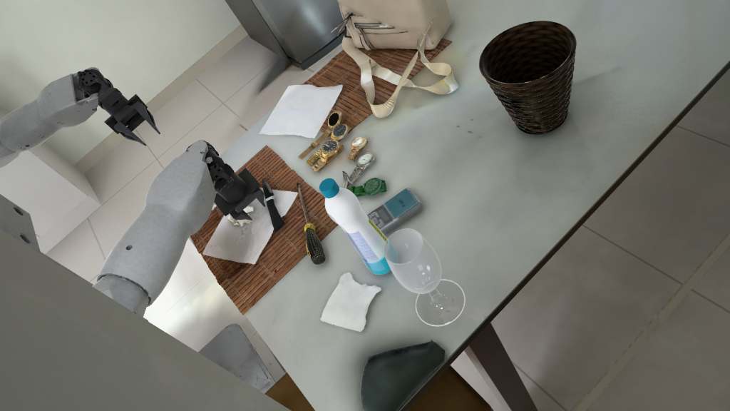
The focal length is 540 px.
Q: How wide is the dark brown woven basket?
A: 17.3 centimetres
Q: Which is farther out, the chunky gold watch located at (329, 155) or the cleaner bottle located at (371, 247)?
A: the chunky gold watch
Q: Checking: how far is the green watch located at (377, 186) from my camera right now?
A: 121.3 centimetres
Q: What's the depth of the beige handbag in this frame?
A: 145.8 centimetres
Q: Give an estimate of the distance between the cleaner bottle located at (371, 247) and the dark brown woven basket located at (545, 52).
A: 53.8 centimetres
